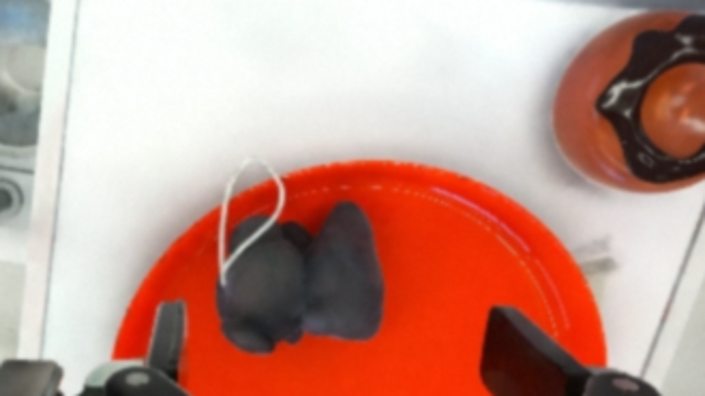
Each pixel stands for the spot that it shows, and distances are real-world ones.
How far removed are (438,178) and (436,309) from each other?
54mm

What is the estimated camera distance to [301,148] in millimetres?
224

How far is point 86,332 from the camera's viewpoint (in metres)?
0.22

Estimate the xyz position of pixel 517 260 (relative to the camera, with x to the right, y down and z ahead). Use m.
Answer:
(0.059, 0.024, 0.247)

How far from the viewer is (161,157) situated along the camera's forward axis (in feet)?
0.70

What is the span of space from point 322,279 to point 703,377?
1342 millimetres

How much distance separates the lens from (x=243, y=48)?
0.21 meters

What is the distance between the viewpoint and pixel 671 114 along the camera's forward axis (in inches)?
8.80

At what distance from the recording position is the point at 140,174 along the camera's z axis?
0.699 feet

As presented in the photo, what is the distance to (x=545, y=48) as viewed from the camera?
234 mm

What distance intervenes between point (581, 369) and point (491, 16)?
0.13 meters

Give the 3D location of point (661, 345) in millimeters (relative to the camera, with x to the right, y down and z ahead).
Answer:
(117, 59, 270)

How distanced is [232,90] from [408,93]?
0.06 meters

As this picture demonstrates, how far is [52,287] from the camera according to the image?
0.707 feet
